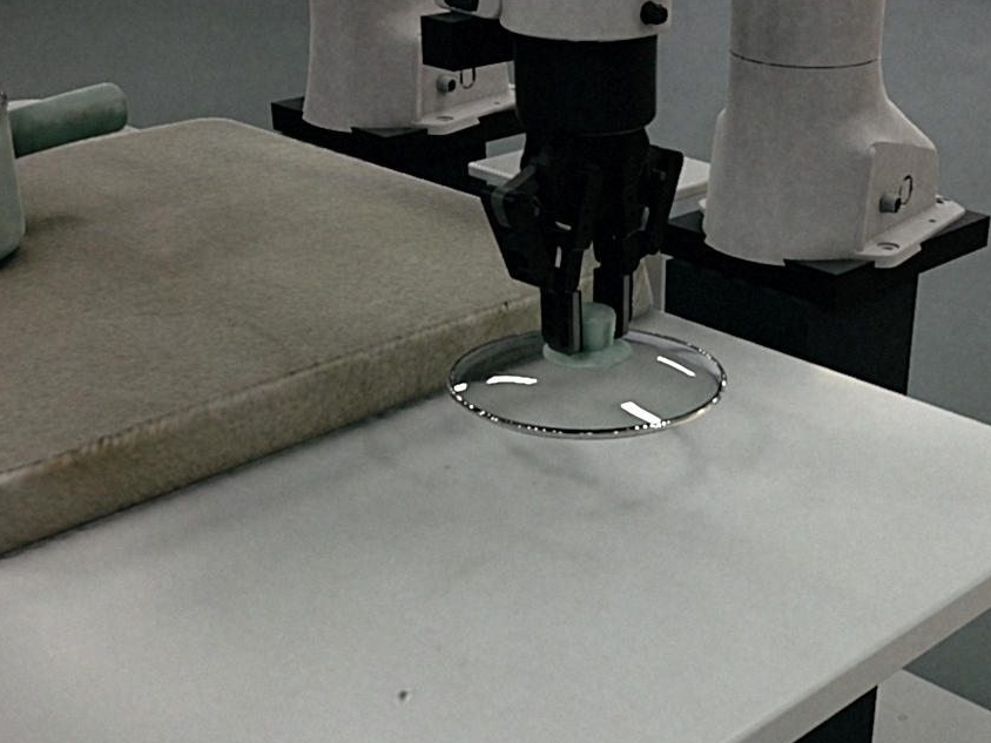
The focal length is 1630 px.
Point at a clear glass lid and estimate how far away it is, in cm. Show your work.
Location: (688, 387)
Edges: (448, 370), (724, 370)
Span in pixels = 724 − 448 = 276 px
Physical span ≈ 15.7 cm
Depth = focal length × physical span ÷ span in pixels = 1630 × 15.7 ÷ 276 = 92.7 cm
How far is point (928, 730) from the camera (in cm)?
202.9
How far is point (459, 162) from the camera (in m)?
1.54
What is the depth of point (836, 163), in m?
1.17
